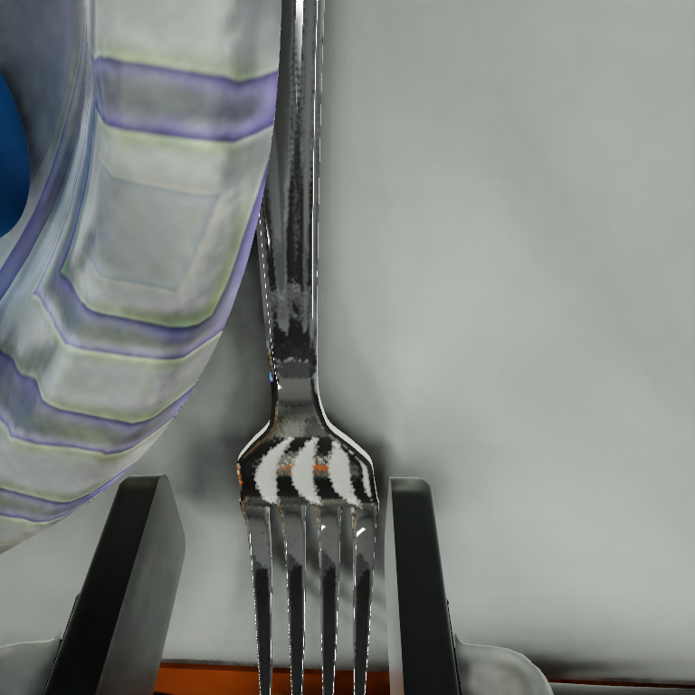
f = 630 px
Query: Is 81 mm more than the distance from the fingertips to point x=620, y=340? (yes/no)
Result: Yes
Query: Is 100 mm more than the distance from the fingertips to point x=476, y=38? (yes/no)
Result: Yes
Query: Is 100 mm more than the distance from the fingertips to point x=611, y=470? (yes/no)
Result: Yes
